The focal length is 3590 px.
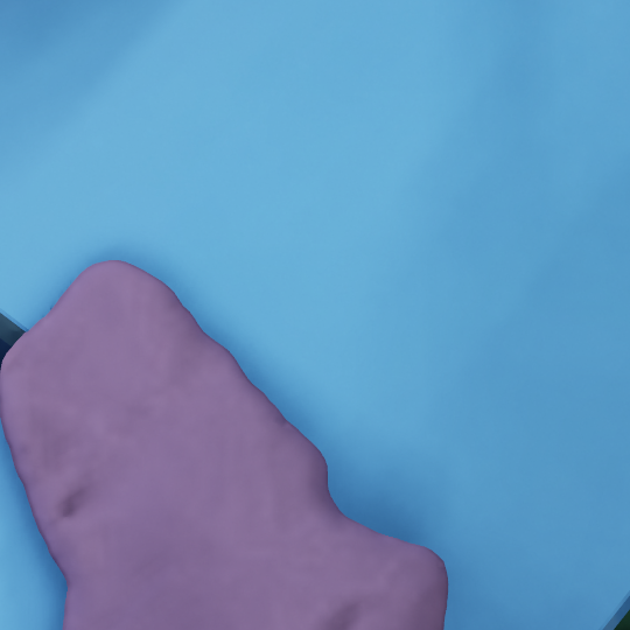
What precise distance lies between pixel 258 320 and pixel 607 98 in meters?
0.117

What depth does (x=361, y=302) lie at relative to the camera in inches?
38.24

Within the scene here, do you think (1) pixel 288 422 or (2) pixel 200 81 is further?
(2) pixel 200 81

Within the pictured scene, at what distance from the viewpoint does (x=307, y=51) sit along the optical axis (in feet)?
3.274

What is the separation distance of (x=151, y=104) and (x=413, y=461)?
12.6cm

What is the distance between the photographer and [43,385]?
0.950 metres

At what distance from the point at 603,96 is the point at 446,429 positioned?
4.24 inches

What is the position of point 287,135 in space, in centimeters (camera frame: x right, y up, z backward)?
(-0.8, 4.9, -98.9)

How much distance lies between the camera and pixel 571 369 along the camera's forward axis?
965mm

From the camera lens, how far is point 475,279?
0.974 metres

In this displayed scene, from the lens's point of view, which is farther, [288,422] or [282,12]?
[282,12]

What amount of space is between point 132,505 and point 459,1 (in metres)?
0.183

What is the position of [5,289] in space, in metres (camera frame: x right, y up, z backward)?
(-0.084, 0.007, -0.971)

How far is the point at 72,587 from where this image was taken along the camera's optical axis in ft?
3.032

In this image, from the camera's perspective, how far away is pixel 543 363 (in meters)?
0.966

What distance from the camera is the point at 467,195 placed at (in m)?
0.983
